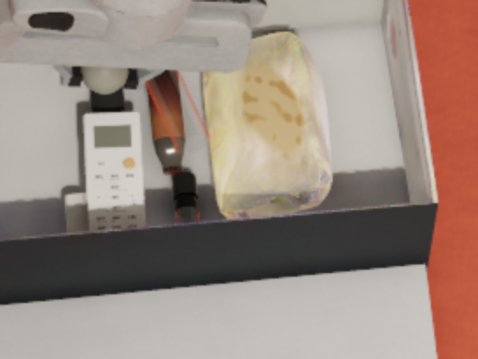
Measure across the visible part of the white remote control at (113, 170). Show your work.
Physical span: about 4.3 cm
Edge pixels: (86, 172), (143, 169)
Apparent span = sqrt((143 - 86)^2 + (172 - 169)^2) = 57 px
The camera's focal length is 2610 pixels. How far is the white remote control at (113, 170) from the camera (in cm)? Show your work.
Depth = focal length * physical span / apparent span = 2610 * 4.3 / 57 = 196.9 cm
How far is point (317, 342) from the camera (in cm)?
196.5
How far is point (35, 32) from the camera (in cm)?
190.2
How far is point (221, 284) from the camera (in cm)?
197.9
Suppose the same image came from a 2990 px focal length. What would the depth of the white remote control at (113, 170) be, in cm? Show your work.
Depth = focal length * physical span / apparent span = 2990 * 4.3 / 57 = 225.6 cm
